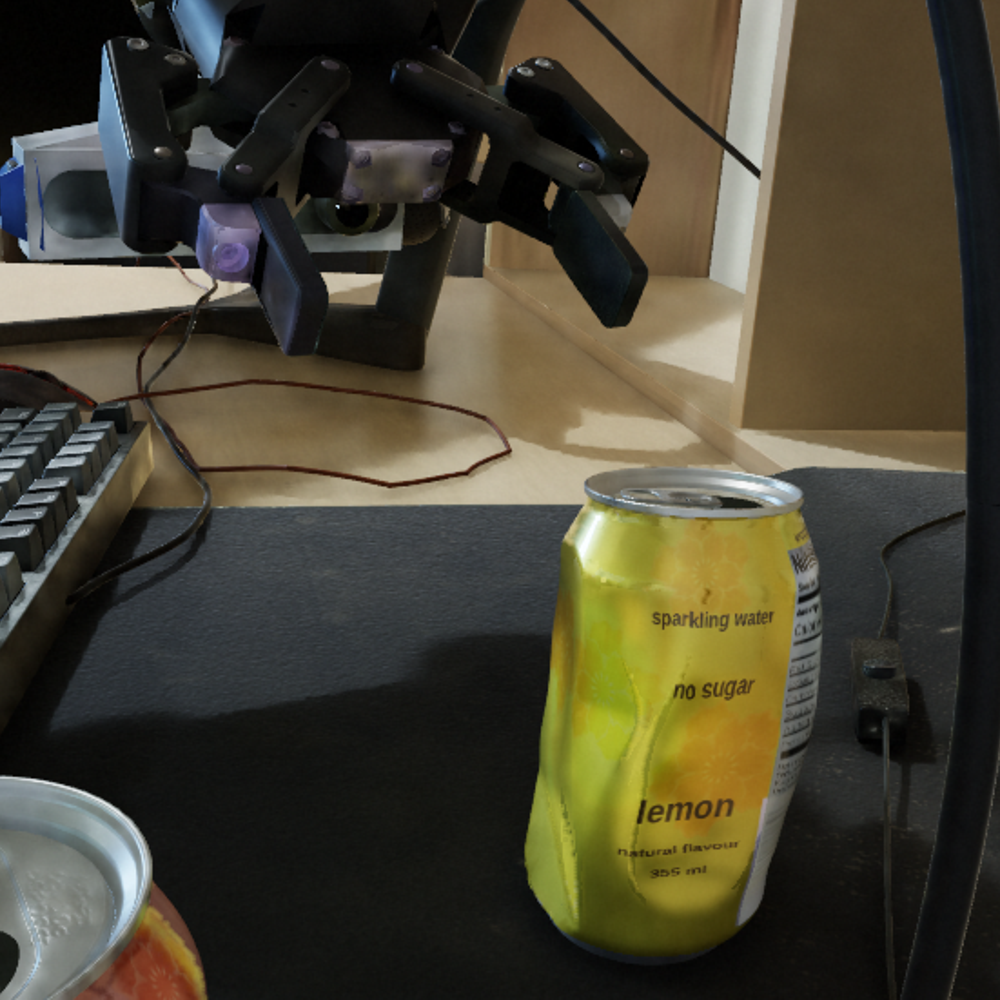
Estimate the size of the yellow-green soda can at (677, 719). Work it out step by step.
True size ~ 12.5 cm
Edges: (647, 965), (708, 468)
Apparent size = sqrt((708 - 647)**2 + (965 - 468)**2) = 501 px
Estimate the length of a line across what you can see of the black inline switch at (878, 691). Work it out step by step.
True size ~ 1.9 cm
Edges: (851, 691), (906, 691)
Apparent size = 906 - 851 = 55 px
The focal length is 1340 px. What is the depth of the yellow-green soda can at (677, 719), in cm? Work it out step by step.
Distance = focal length * true size / apparent size = 1340 * 12.5 / 501 = 33.4 cm
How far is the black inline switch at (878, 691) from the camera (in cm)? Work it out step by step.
Distance = focal length * true size / apparent size = 1340 * 1.9 / 55 = 46.3 cm
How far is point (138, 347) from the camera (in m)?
0.935
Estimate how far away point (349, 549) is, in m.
0.592
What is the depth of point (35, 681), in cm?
45.0
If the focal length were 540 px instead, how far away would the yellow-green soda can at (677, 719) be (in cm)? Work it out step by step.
Distance = focal length * true size / apparent size = 540 * 12.5 / 501 = 13.5 cm
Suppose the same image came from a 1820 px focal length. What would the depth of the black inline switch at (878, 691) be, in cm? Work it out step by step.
Distance = focal length * true size / apparent size = 1820 * 1.9 / 55 = 62.9 cm
